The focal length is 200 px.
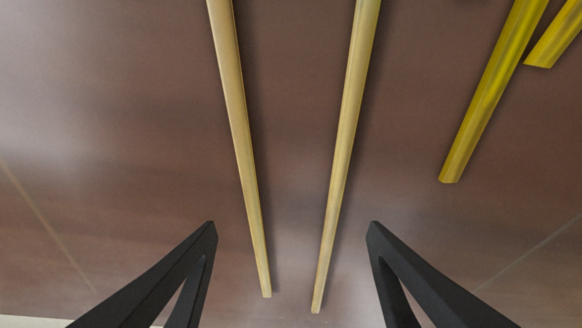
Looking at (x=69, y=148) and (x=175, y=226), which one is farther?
(x=175, y=226)

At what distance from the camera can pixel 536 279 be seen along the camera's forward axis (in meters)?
0.161

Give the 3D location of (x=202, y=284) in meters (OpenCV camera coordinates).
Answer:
(-0.037, 0.051, 0.085)

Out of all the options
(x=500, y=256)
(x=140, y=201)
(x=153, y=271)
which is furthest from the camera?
(x=500, y=256)

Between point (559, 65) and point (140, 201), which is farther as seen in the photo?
point (140, 201)

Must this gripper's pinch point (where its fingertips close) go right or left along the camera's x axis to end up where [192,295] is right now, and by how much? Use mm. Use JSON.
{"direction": "left", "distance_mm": 40}

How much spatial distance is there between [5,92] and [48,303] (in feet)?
0.733

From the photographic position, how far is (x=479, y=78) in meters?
0.079

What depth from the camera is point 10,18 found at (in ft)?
0.229

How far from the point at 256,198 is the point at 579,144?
0.519 ft

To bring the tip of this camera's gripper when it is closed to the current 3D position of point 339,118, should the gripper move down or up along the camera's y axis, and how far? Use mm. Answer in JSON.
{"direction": "up", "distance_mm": 52}

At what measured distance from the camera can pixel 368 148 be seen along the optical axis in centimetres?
9.7

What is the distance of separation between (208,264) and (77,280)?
0.168m

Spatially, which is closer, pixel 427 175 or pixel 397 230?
pixel 427 175

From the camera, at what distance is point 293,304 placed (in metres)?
0.187

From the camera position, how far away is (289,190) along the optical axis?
0.111 m

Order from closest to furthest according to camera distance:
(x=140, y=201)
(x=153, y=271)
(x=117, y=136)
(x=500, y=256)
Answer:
(x=153, y=271) < (x=117, y=136) < (x=140, y=201) < (x=500, y=256)

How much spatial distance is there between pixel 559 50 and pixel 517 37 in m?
0.017

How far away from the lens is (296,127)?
0.091 meters

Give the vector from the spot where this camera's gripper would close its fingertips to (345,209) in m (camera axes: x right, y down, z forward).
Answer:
(0.032, -0.005, 0.019)

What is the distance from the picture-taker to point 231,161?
0.101m

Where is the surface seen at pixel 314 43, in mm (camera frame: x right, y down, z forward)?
(9, -44, 73)

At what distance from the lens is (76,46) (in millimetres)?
74

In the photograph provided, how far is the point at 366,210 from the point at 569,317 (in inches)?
10.77

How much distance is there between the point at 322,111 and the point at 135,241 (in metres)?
0.151

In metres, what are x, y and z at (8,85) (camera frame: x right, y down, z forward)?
(-0.115, -0.032, 0.082)

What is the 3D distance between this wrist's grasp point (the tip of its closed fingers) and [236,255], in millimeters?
70
